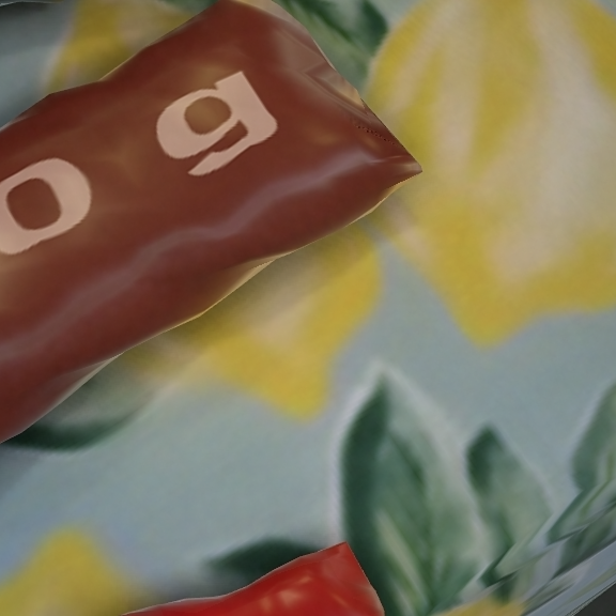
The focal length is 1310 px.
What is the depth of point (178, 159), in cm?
23.9
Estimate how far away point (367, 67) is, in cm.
28.7
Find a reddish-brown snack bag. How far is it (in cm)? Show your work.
Location: (2, 288)
Edge pixels: (0, 127), (133, 347)
Size in the image = √((133 - 0)² + (347 - 127)²) = 257 px
Actual size ≈ 4.7 cm
Distance from the camera = focal length × actual size / size in the image = 1310 × 4.7 / 257 = 24.0 cm
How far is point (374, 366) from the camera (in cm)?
26.0
